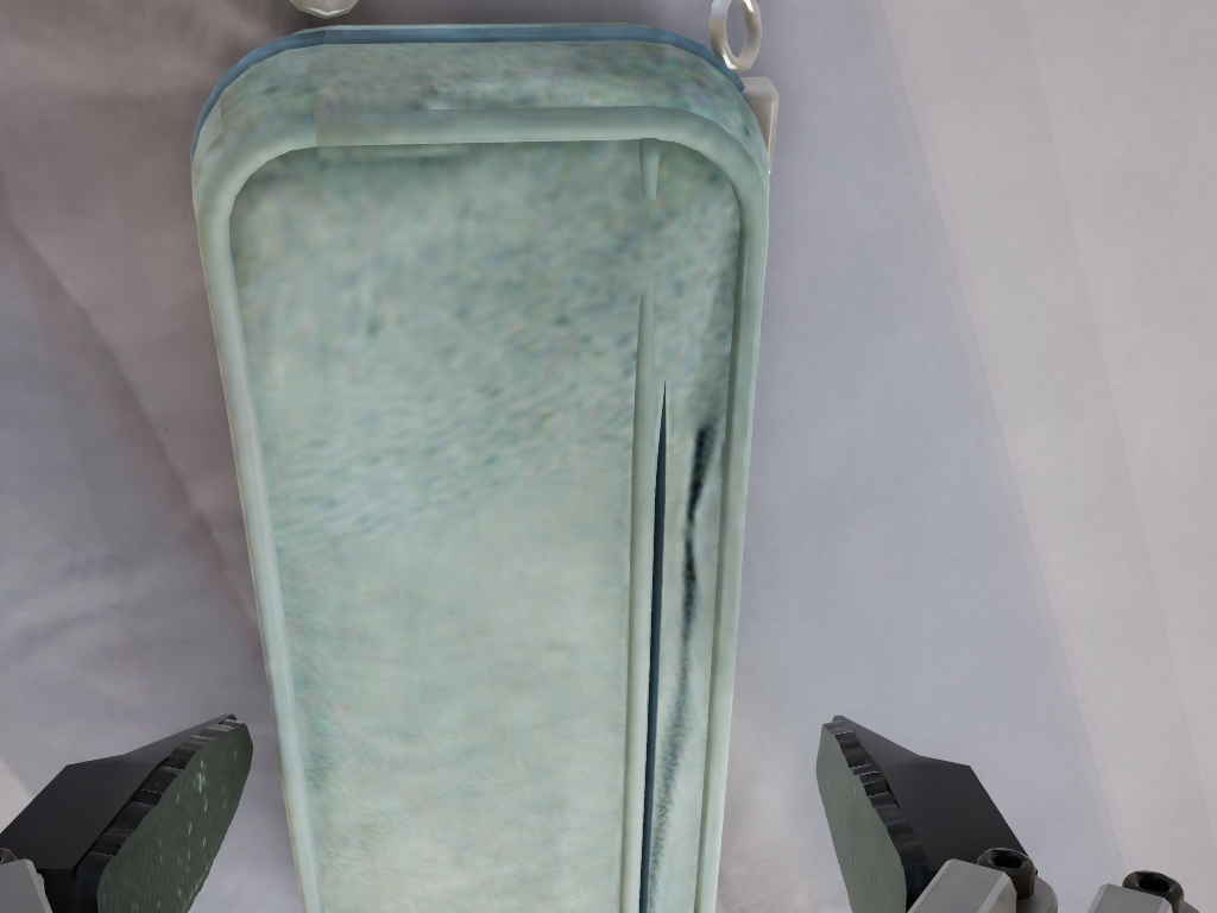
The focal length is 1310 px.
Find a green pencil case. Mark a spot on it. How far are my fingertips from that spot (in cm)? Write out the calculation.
Where the fingertips would meet: pixel (537, 715), depth ≈ 20.2 cm
Green pencil case: pixel (479, 402), depth ≈ 15.5 cm
Forward = object depth - fingertip depth = 15.5 - 20.2 = -4.7 cm
Right of the fingertips ≈ -0.4 cm
Down from the fingertips ≈ -4.6 cm
Total distance = √(forward² + right² + down²) = √((-4.7)² + (-0.4)² + (-4.6)²) = 6.6 cm
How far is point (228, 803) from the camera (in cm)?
18.2
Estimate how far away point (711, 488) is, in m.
0.169
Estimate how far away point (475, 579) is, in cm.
17.0
